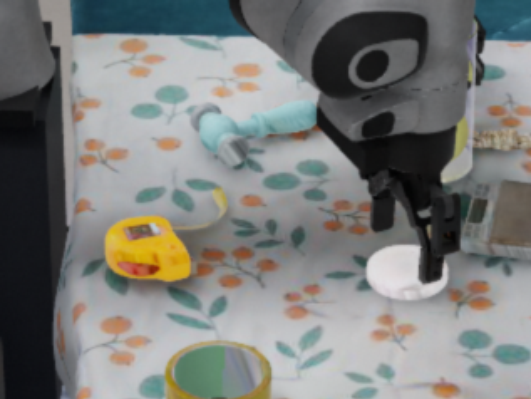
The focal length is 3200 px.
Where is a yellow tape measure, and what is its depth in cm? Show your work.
Position in the image: (146, 237)
Opposite edges: (105, 243), (187, 251)
Size in pixels = √((187 − 105)² + (251 − 243)²) = 82 px
Physical size ≈ 7.7 cm
Depth = focal length × physical size ÷ size in pixels = 3200 × 7.7 ÷ 82 = 300.5 cm
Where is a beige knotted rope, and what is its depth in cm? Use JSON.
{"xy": [498, 138], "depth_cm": 318.5}
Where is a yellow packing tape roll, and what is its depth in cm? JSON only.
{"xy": [210, 373], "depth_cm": 282.0}
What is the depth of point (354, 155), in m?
2.844
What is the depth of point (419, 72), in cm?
281.8
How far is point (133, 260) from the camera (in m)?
2.952
